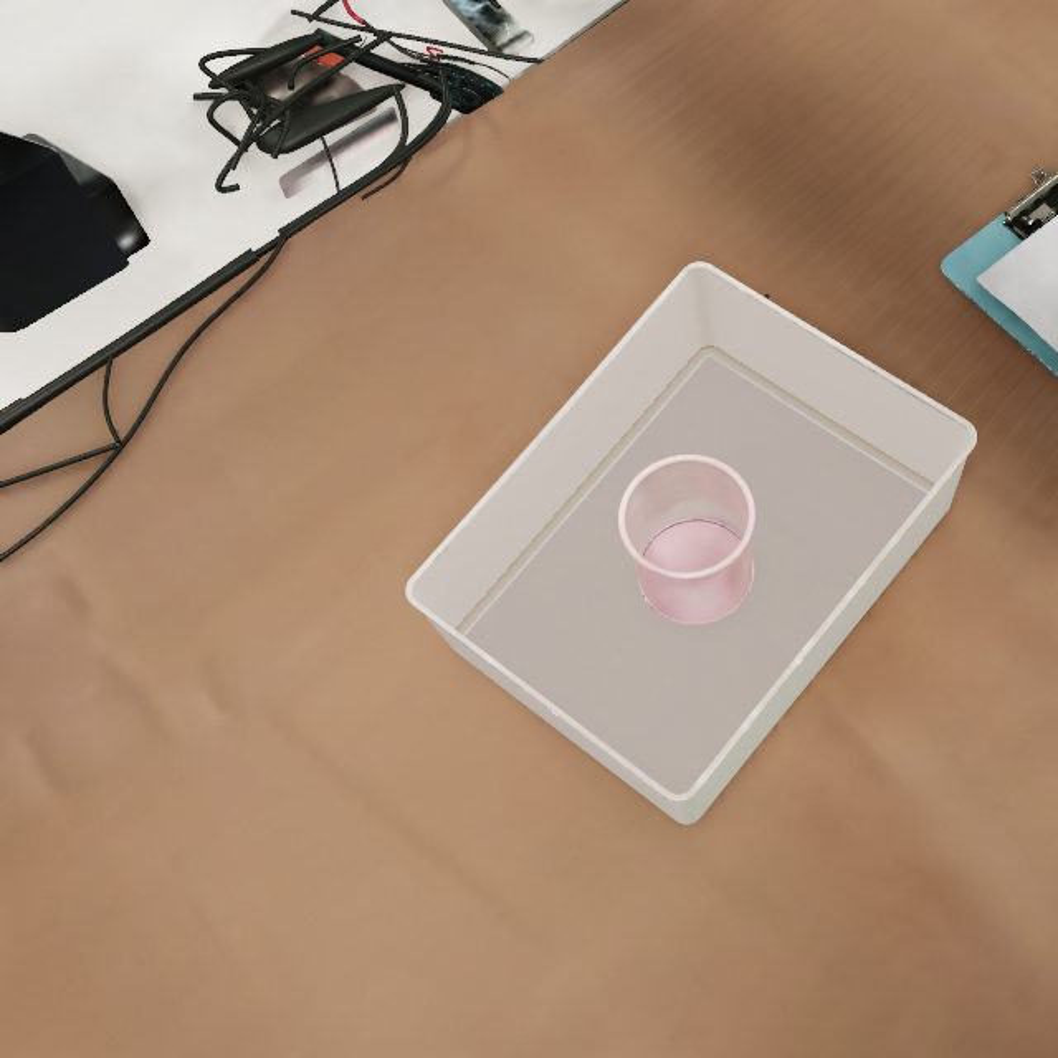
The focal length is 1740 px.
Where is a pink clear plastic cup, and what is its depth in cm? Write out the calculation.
Position in the image: (710, 562)
Endpoints: (621, 540), (752, 540)
Span in pixels = 752 - 621 = 131 px
Physical span ≈ 8.6 cm
Distance from the camera = focal length * physical span / span in pixels = 1740 * 8.6 / 131 = 114.2 cm
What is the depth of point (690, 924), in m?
1.136
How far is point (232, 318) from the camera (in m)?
1.391
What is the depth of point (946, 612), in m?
1.198
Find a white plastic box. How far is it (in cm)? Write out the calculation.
Position in the image: (511, 590)
Endpoints: (540, 716), (841, 344)
Span in pixels = sqrt((841 - 540)^2 + (716 - 344)^2) = 479 px
Physical span ≈ 33.4 cm
Distance from the camera = focal length * physical span / span in pixels = 1740 * 33.4 / 479 = 121.3 cm
